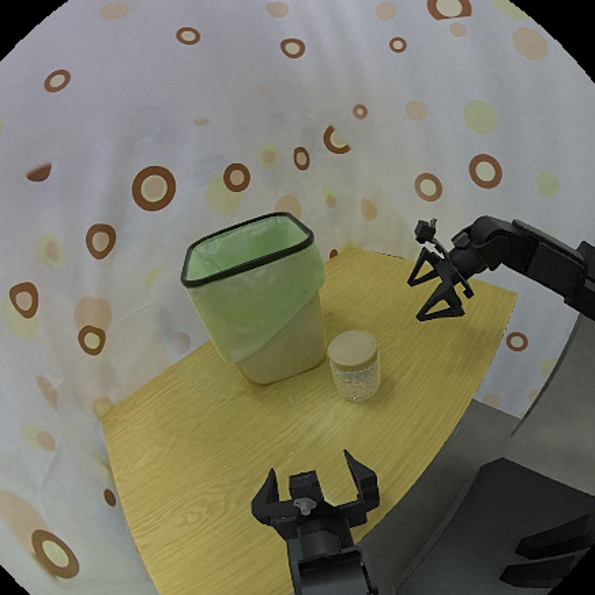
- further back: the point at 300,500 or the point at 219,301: the point at 219,301
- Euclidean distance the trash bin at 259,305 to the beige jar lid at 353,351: 165 millimeters
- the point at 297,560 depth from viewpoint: 158 millimeters
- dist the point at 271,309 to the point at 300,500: 290 millimeters
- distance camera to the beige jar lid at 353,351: 406 millimeters
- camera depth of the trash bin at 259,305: 407 millimeters
